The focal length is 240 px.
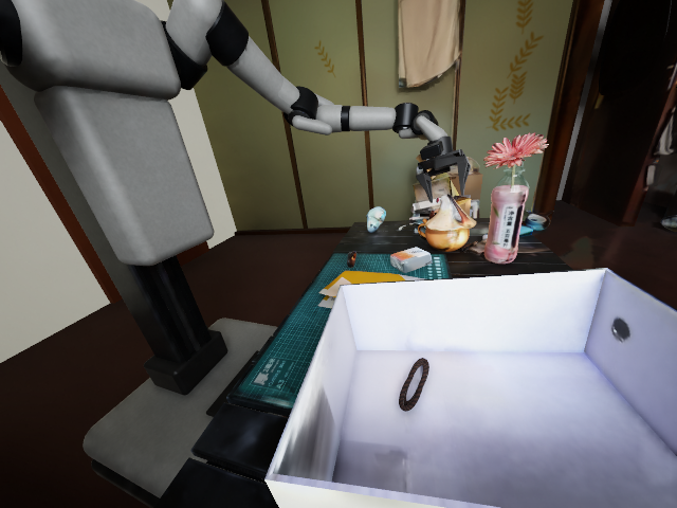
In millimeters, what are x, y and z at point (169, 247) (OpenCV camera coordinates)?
(-324, -13, 459)

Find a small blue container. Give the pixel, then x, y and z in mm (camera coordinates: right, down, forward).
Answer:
(542, 221), at (1516, -240, 1779)

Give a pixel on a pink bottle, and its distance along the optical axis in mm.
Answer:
(512, 213), 476 mm

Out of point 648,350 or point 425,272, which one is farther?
point 425,272

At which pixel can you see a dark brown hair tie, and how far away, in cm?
(409, 403), 25.2 cm

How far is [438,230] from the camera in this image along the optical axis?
0.574 m

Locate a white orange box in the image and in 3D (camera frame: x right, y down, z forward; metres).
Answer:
(416, 259), at (0.175, 0.013, 0.538)

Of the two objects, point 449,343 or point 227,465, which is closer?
point 227,465

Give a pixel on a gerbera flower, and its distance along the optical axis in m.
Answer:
(498,155), 0.469 m

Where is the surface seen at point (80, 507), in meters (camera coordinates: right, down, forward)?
(-0.644, 0.633, 0.597)

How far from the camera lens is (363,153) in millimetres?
2022

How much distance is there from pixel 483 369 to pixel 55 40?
65.2 centimetres

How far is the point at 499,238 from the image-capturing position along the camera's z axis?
507mm

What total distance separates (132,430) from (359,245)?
723mm

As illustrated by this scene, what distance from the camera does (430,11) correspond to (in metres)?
1.483

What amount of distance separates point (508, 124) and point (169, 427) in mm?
2364

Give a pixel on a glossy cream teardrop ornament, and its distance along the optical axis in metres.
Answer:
(450, 210), 0.570 metres

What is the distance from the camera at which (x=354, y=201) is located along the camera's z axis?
221.2cm

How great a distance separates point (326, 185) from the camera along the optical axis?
2.219 metres

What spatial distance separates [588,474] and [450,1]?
216.3cm

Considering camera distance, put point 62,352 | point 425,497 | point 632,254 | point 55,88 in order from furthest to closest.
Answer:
point 632,254 → point 62,352 → point 55,88 → point 425,497

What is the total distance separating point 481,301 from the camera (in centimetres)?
27.4

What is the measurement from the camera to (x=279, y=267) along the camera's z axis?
1.756 meters
